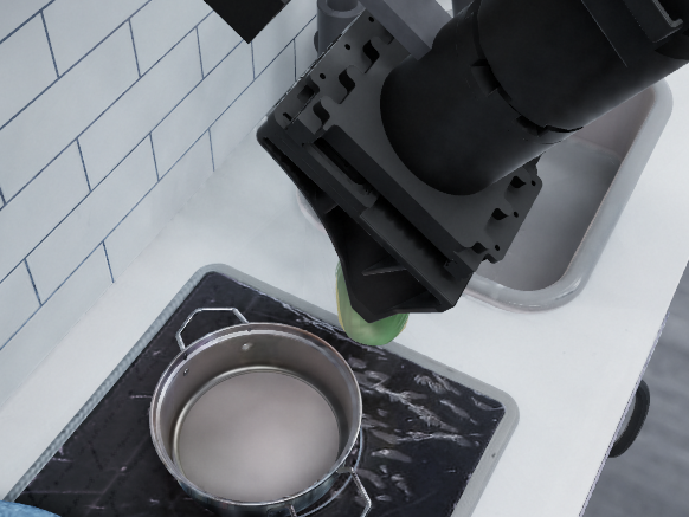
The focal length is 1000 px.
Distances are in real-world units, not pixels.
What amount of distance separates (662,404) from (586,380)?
79.6cm

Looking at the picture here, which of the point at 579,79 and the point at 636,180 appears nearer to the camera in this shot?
the point at 579,79

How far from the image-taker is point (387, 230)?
1.233ft

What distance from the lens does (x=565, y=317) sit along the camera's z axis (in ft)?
1.803

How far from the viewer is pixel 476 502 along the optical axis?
47.5 cm

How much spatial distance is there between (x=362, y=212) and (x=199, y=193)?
0.251 meters

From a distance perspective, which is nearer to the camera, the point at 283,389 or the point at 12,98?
the point at 12,98

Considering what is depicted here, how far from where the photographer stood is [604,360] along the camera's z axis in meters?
0.532

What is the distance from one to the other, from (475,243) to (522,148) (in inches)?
1.81

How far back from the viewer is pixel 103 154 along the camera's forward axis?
0.500m

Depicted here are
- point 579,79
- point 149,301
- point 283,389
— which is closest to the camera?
point 579,79

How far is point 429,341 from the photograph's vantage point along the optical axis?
0.538 metres

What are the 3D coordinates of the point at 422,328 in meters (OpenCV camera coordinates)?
(0.042, 0.038, 0.543)

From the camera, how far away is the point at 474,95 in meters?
0.324

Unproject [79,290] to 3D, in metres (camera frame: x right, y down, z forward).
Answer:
(-0.141, 0.017, 0.531)

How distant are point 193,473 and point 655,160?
350 millimetres

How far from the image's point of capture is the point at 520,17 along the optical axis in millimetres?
302
